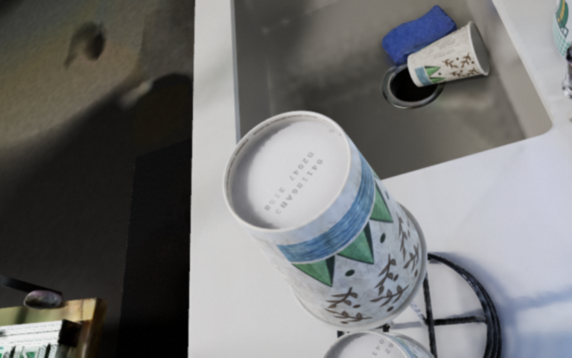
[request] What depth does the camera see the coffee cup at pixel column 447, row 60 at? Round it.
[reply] 76 centimetres
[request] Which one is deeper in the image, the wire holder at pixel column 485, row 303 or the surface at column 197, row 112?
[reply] The surface at column 197, row 112
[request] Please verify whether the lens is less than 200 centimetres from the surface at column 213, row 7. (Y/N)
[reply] Y
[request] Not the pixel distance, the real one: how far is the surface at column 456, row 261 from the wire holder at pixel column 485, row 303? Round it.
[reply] 7 centimetres
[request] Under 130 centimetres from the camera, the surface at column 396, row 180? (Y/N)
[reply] Y
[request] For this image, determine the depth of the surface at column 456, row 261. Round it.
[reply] 50 centimetres
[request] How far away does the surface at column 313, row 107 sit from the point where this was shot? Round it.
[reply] 91 centimetres
